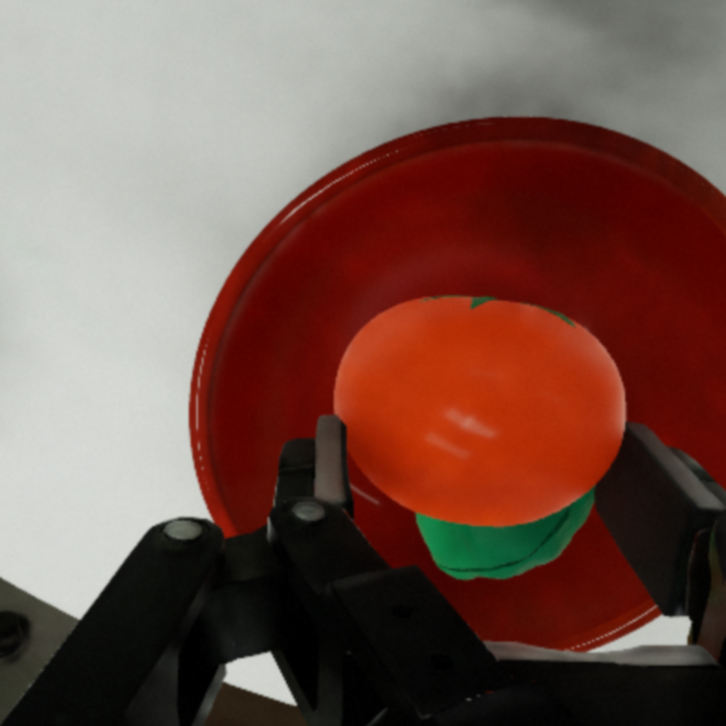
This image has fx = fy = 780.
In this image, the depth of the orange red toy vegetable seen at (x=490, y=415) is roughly 135 mm.
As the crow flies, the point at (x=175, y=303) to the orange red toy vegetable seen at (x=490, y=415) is 142 mm.
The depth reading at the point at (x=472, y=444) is 136 mm.
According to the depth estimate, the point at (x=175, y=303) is 247 mm from the camera.
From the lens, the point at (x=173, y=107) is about 226 mm away.
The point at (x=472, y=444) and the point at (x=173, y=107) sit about 147 mm from each other.
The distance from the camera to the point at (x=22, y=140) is 227 mm.
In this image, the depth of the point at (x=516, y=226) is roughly 233 mm.
